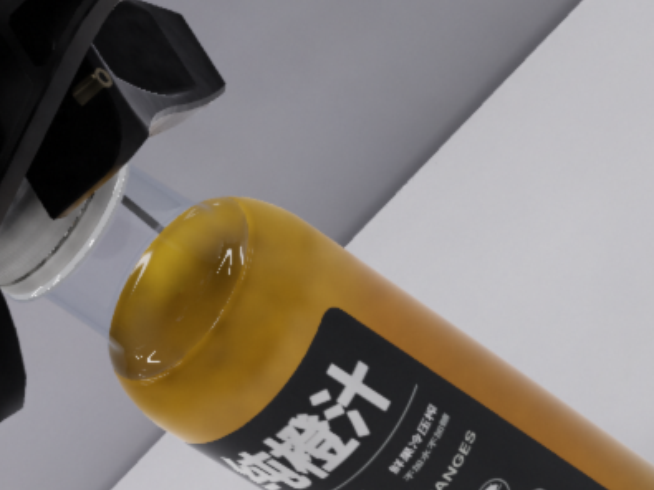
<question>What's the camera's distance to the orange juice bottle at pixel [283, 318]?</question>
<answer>about 394 millimeters</answer>
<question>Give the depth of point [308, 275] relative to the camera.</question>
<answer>about 400 millimeters</answer>
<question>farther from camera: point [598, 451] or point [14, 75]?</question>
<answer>point [598, 451]</answer>
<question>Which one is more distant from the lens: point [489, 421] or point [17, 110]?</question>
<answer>point [489, 421]</answer>
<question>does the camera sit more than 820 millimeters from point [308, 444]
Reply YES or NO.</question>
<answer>NO</answer>
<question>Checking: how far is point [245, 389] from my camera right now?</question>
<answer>about 395 millimeters</answer>
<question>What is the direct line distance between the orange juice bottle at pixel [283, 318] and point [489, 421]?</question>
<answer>about 58 millimeters</answer>
